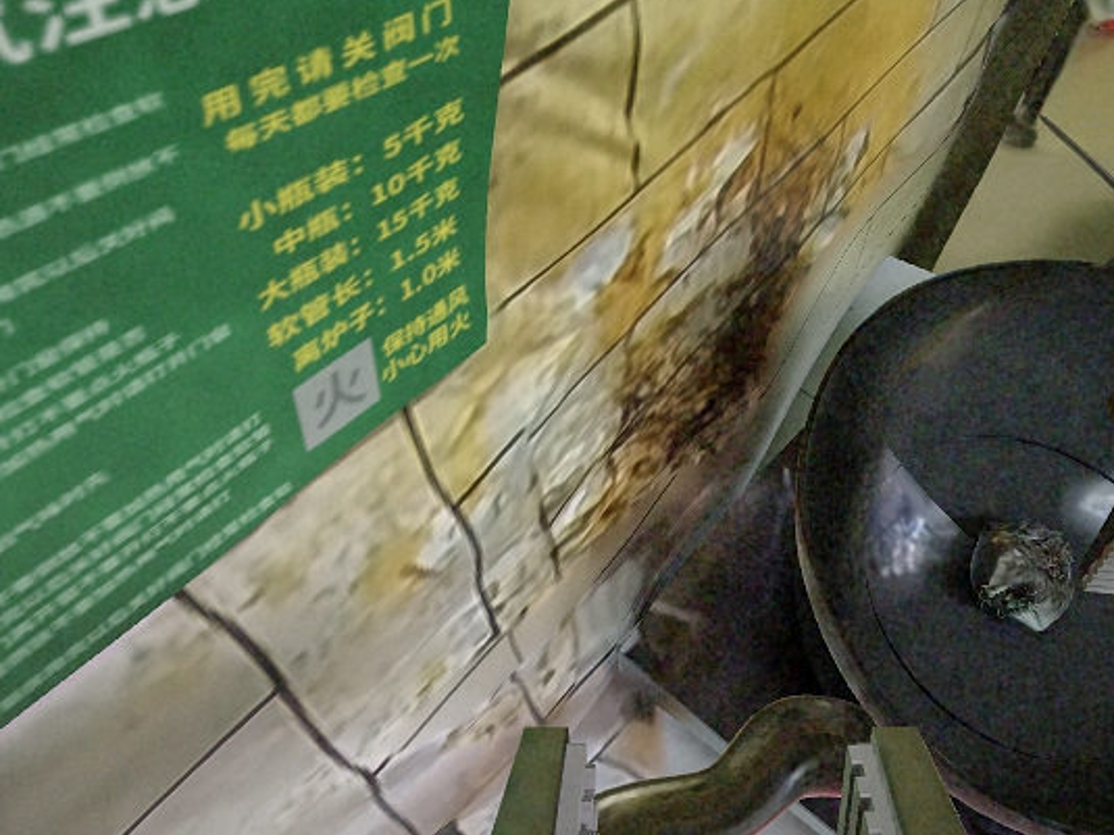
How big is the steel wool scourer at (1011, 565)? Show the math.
Real size ≈ 5.6 cm
Endpoints: (974, 550), (1074, 592)
Size in pixels = √((1074 − 974)² + (592 − 550)²) = 108 px
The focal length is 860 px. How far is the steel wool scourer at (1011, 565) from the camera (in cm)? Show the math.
Distance = focal length × real size ÷ size in pixels = 860 × 5.6 ÷ 108 = 44.6 cm
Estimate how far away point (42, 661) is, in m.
0.174
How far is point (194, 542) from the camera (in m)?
0.196
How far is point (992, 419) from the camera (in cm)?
51.2
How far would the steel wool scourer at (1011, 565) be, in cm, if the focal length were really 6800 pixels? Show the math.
Distance = focal length × real size ÷ size in pixels = 6800 × 5.6 ÷ 108 = 352.6 cm
